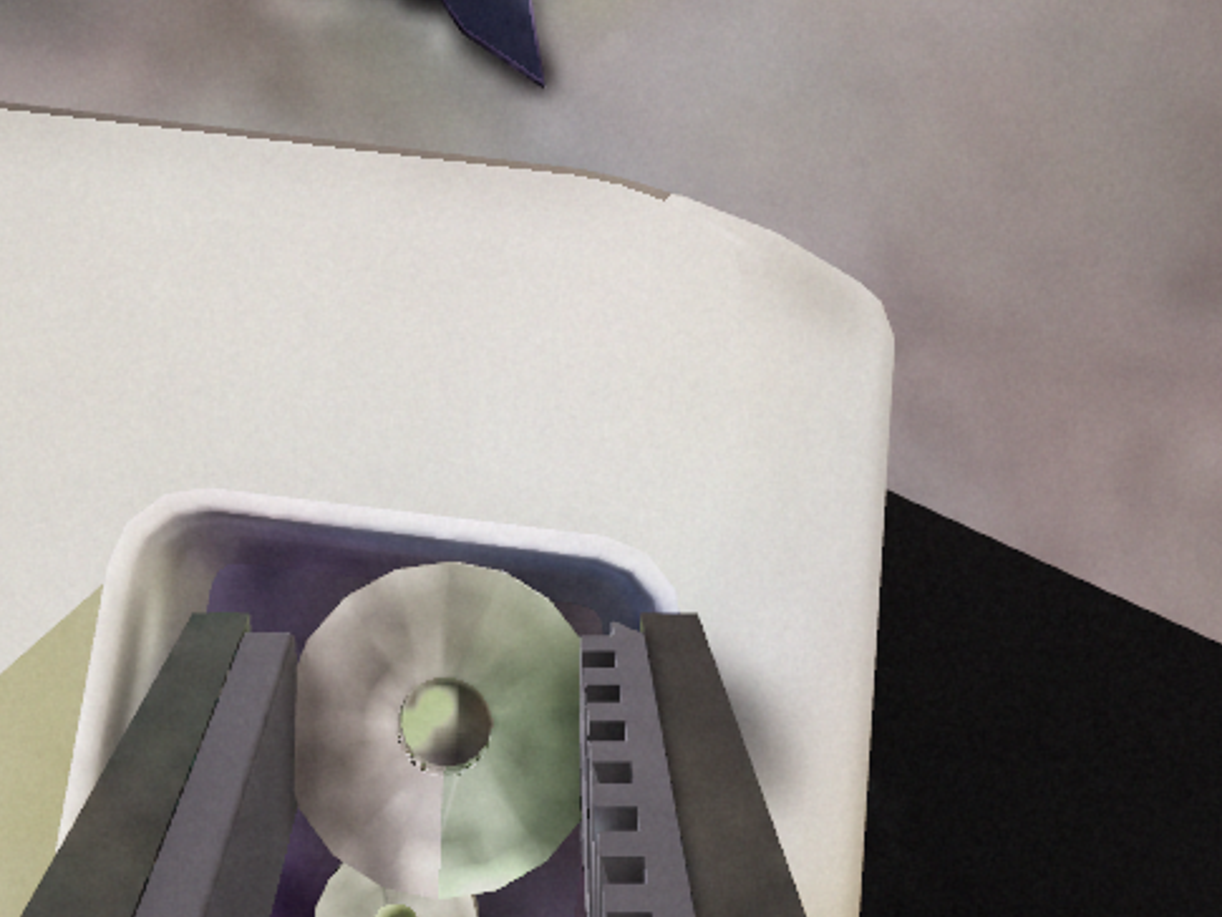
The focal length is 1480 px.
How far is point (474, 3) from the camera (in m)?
1.003
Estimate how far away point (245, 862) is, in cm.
7.4
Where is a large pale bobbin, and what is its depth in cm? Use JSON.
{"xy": [396, 691], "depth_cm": 9.1}
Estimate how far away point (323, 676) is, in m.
0.092
